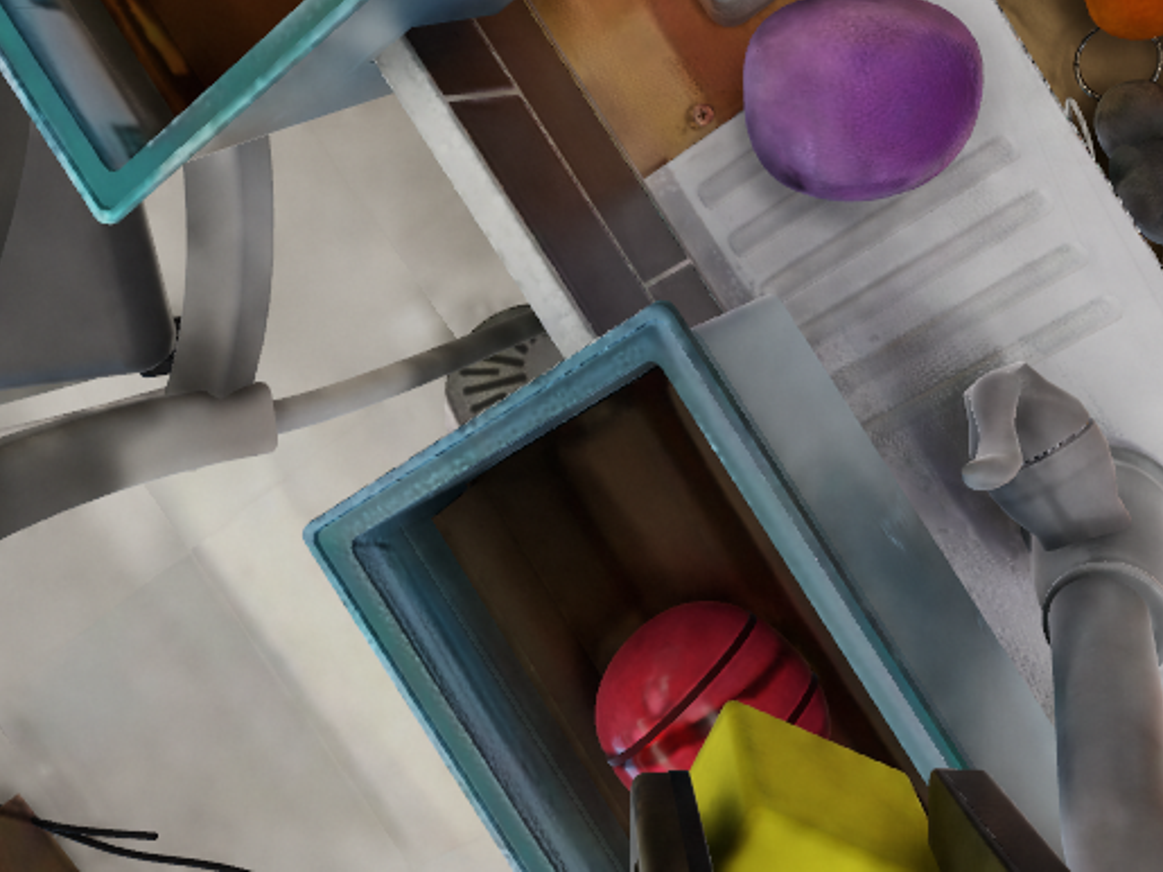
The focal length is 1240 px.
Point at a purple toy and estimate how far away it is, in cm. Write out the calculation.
Pixel: (816, 132)
Endpoints: (742, 96), (981, 96)
Apparent span = 981 - 742 = 239 px
Actual span ≈ 6.5 cm
Distance = focal length · actual span / apparent span = 1240 · 6.5 / 239 = 33.7 cm
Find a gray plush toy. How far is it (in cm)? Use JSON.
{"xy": [1157, 166], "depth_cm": 38.7}
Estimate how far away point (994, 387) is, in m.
0.32
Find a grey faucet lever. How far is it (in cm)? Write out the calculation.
Pixel: (1048, 475)
Endpoints: (1006, 366), (1061, 547)
Apparent span = √((1061 - 1006)² + (547 - 366)²) = 189 px
Actual span ≈ 4.9 cm
Distance = focal length · actual span / apparent span = 1240 · 4.9 / 189 = 32.1 cm
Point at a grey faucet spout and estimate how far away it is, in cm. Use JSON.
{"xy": [1109, 794], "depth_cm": 21.7}
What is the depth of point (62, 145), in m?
0.27
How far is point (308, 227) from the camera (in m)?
1.12
